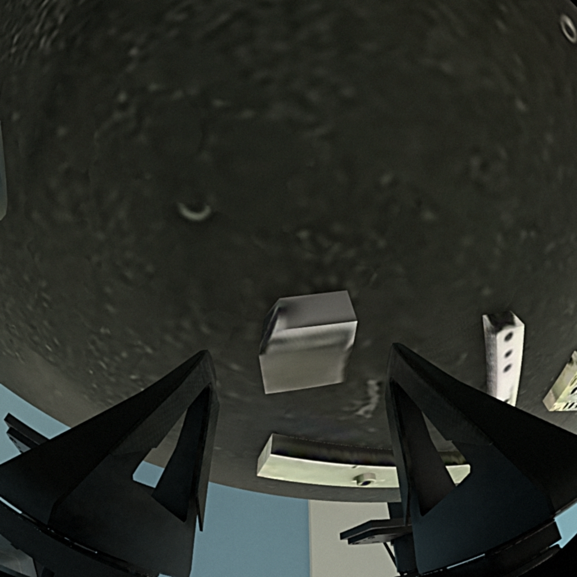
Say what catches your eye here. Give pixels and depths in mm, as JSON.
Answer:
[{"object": "long white bar", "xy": [362, 470], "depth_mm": 157}, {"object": "narrow white bracket", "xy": [506, 334], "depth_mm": 101}, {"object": "small grey block", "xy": [311, 323], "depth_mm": 91}]

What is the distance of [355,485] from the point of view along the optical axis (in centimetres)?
17.1

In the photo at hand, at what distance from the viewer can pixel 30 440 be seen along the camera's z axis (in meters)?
0.186

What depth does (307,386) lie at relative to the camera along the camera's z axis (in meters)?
0.109

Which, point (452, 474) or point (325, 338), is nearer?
point (325, 338)

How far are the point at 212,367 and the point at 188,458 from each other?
3.6 centimetres

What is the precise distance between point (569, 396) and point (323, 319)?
0.242 meters

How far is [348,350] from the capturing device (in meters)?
0.095

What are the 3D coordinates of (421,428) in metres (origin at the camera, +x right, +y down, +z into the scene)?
(0.043, 0.046, 0.078)

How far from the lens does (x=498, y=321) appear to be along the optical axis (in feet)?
0.346

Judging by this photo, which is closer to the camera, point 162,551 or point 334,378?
point 162,551

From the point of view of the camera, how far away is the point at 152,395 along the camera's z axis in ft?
0.206

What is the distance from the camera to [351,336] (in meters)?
0.091

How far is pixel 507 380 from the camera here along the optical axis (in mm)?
118

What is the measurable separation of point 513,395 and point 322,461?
12.4 cm

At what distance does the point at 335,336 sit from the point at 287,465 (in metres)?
0.113

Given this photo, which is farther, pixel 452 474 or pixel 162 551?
pixel 452 474

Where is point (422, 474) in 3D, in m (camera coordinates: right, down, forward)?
(0.041, 0.057, 0.067)
